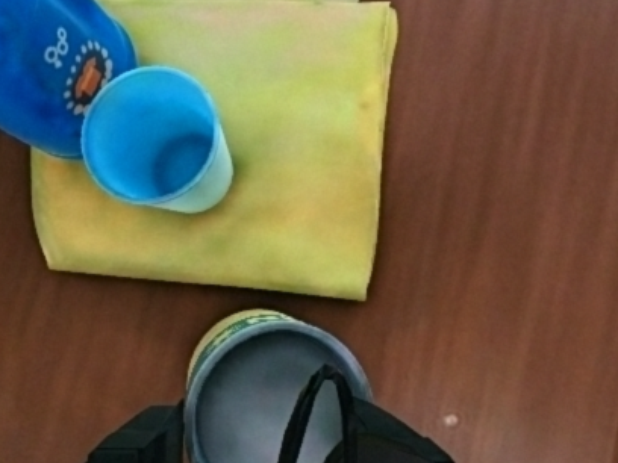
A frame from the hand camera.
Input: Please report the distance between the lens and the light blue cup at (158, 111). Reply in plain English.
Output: The light blue cup at (158, 111) sits about 17.1 centimeters away.
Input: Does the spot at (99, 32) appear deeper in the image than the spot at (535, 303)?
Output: nope
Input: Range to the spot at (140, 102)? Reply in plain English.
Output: Roughly 16.0 centimeters.
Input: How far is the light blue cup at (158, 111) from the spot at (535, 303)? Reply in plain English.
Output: About 19.2 centimeters apart.
